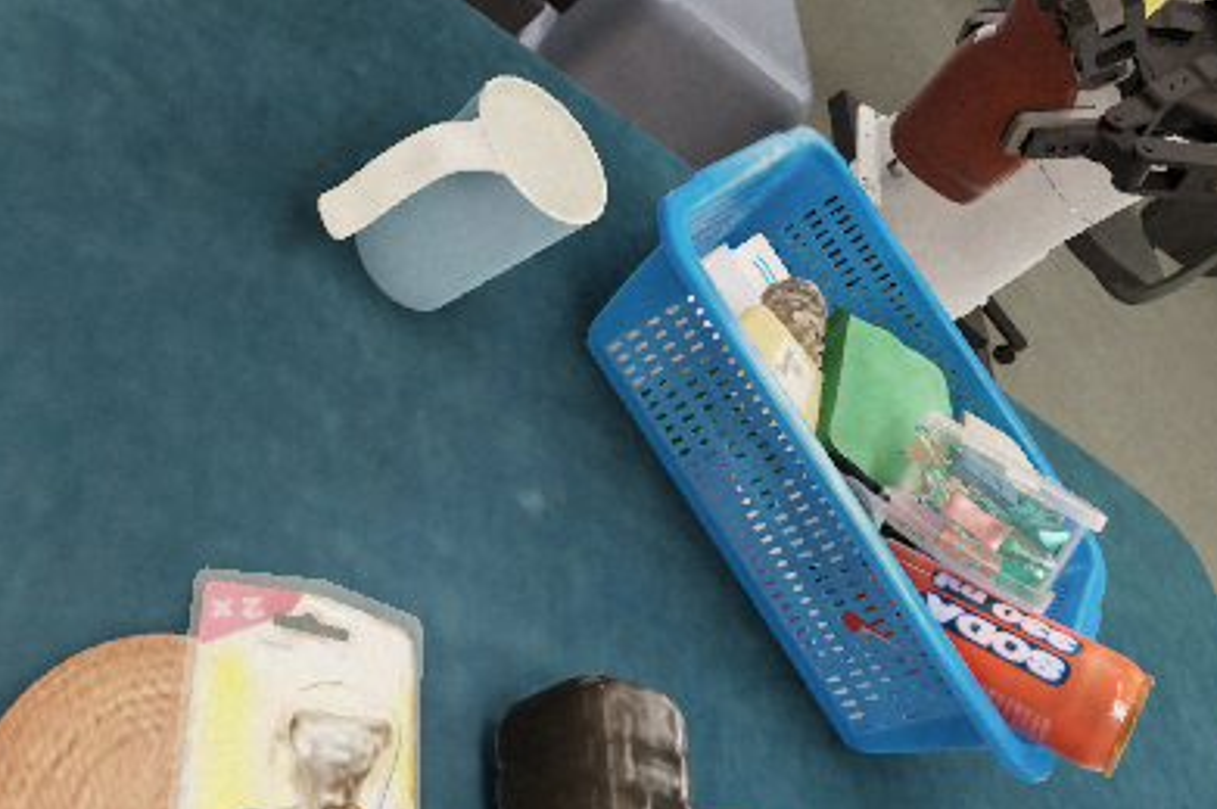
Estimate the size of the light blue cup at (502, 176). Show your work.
Physical size ≈ 12.6 cm
Opposite edges: (364, 270), (578, 125)
Size in pixels = sqrt((578 - 364)^2 + (270 - 125)^2) = 258 px
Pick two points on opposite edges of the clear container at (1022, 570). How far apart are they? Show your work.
Physical size ≈ 5.0 cm
Opposite edges: (952, 569), (1006, 482)
Size in pixels = sqrt((1006 - 952)^2 + (569 - 482)^2) = 102 px
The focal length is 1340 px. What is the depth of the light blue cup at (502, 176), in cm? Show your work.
Depth = focal length * physical size / size in pixels = 1340 * 12.6 / 258 = 65.4 cm
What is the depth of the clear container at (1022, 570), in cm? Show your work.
Depth = focal length * physical size / size in pixels = 1340 * 5.0 / 102 = 65.7 cm
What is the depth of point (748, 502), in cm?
71.9
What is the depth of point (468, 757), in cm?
54.6
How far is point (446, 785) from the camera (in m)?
0.531
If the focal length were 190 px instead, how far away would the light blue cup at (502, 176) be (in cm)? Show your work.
Depth = focal length * physical size / size in pixels = 190 * 12.6 / 258 = 9.3 cm
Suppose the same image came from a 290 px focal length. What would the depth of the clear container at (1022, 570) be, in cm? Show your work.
Depth = focal length * physical size / size in pixels = 290 * 5.0 / 102 = 14.2 cm
